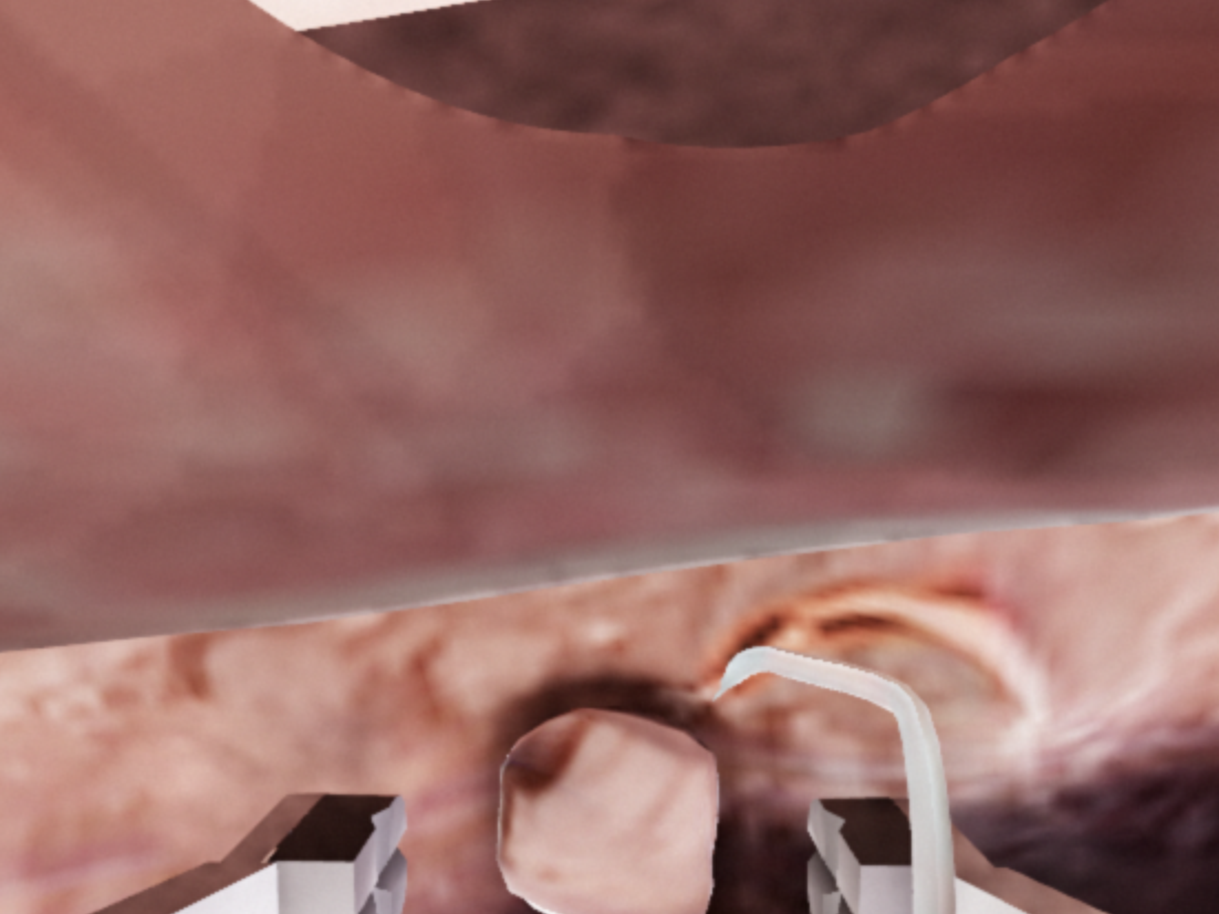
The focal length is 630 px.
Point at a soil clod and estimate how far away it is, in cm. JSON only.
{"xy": [605, 775], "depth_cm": 8.8}
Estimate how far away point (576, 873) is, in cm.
8.8
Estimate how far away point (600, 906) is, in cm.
9.1
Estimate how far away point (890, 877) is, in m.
0.068
